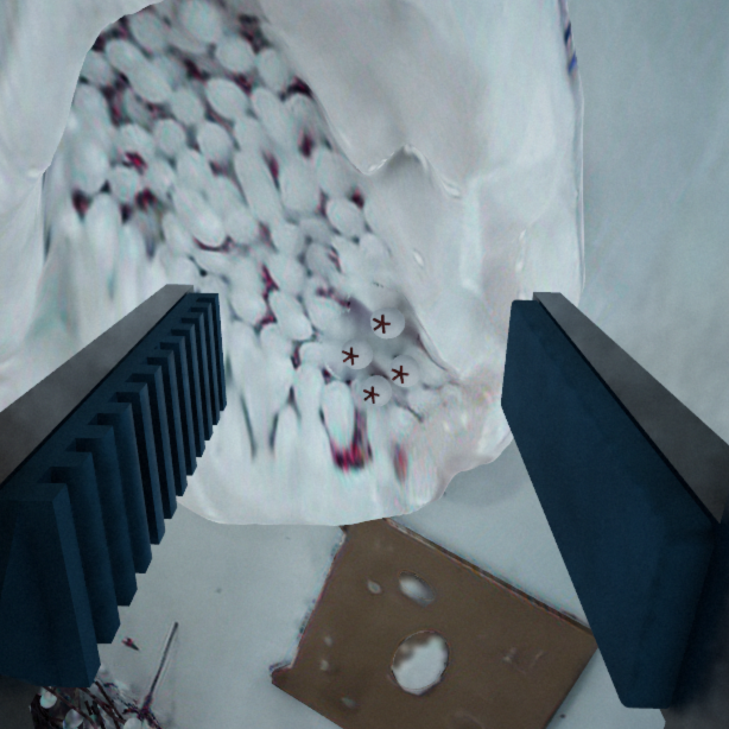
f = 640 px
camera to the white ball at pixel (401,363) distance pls About 281 millimetres
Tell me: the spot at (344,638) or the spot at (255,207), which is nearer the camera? The spot at (255,207)
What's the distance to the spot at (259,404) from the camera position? About 288 millimetres
